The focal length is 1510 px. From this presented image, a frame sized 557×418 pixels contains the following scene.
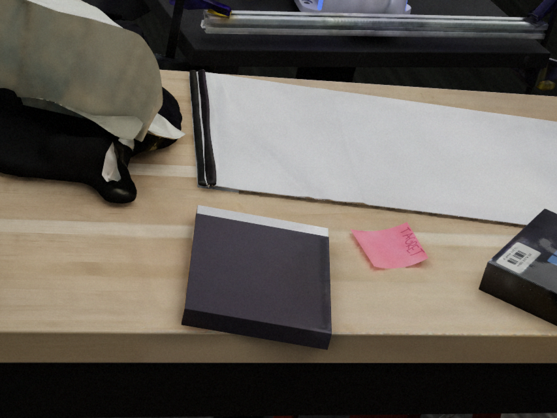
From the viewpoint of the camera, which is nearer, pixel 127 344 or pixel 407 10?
pixel 127 344

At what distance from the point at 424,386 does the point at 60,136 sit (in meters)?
0.491

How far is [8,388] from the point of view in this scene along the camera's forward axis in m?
1.477

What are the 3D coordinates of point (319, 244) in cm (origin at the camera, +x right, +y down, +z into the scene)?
(4.5, 3.9, 164.9)

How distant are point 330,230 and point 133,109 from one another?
263 millimetres

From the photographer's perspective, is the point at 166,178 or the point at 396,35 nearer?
the point at 166,178

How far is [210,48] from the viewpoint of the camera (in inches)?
81.62

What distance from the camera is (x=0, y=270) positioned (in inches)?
59.83

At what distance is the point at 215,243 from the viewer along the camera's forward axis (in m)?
1.608

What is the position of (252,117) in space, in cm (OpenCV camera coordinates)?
(-3.3, -11.6, 191.7)

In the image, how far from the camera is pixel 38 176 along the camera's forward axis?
1682 millimetres

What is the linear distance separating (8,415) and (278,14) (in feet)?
2.717

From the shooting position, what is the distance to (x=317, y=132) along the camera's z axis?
1.917 meters

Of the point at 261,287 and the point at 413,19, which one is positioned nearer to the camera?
the point at 261,287

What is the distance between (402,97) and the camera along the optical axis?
6.817 feet

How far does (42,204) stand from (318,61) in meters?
0.628

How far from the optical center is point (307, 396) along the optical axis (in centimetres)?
158.5
